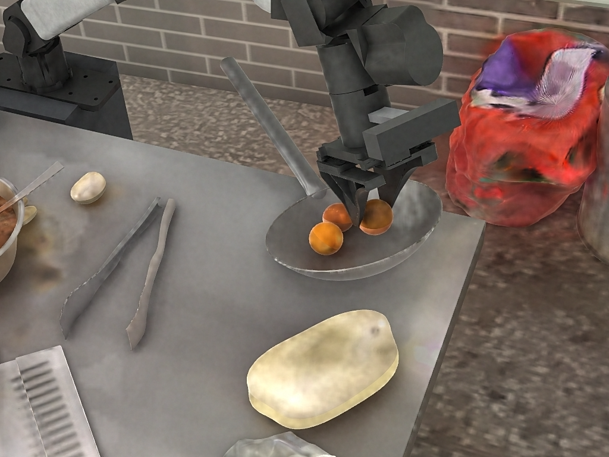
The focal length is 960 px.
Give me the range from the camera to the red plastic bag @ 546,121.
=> 205.4 centimetres
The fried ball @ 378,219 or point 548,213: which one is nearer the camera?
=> the fried ball @ 378,219
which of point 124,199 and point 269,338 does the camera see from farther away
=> point 124,199
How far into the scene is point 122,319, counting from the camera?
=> 102.0 centimetres
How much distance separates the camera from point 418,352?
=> 97.2 centimetres
